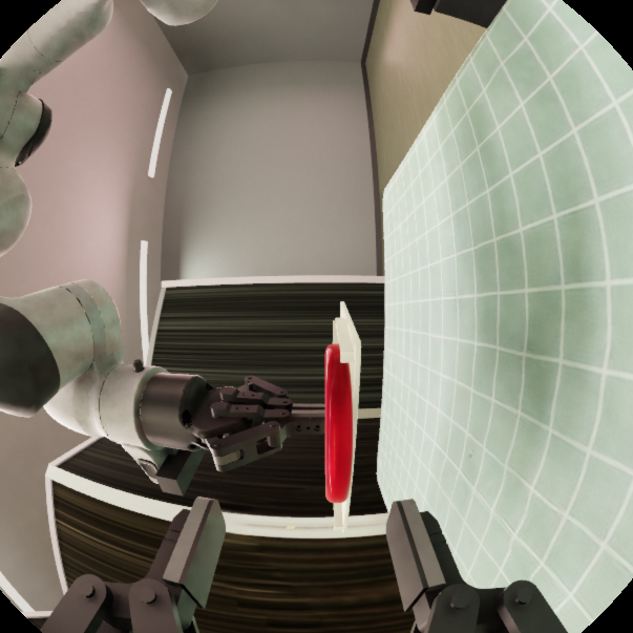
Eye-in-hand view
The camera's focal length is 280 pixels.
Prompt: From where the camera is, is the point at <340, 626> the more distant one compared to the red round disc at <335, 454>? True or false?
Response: True

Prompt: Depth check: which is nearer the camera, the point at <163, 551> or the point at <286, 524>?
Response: The point at <163, 551>

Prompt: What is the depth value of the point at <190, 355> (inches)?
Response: 50 inches

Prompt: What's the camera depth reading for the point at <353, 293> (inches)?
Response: 55 inches

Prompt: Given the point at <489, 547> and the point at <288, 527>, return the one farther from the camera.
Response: The point at <288, 527>

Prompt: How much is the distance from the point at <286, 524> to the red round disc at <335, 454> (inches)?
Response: 24 inches

